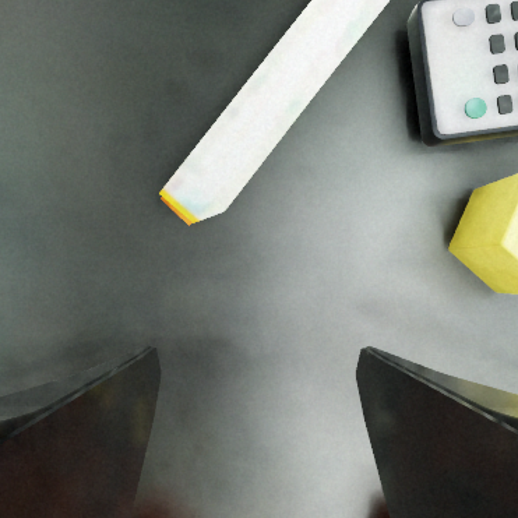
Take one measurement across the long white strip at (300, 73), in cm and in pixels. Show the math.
Real size ~ 2.2 cm
Edges: (272, 51), (319, 88)
Size in the image = sqrt((319 - 272)**2 + (88 - 51)**2) = 60 px
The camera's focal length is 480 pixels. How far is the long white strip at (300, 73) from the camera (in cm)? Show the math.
Distance from the camera = focal length * real size / size in the image = 480 * 2.2 / 60 = 17.6 cm
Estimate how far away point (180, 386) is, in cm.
18.6
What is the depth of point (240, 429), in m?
0.187
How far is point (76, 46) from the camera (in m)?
0.185
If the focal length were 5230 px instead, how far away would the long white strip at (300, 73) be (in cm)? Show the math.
Distance from the camera = focal length * real size / size in the image = 5230 * 2.2 / 60 = 191.8 cm
